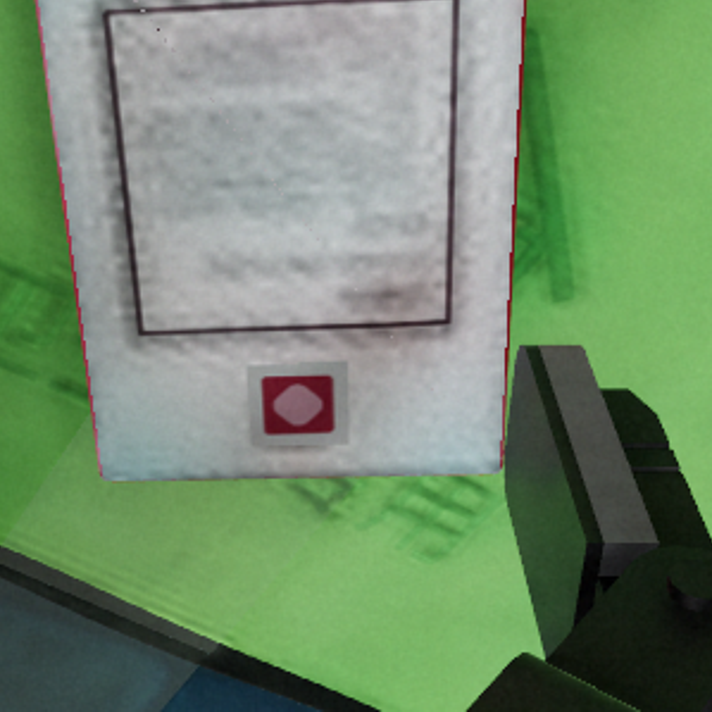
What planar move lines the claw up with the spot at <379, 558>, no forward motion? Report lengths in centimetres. 3.7 centimeters right; 9.7 centimeters down
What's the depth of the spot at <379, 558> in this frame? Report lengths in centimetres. 28.3 centimeters
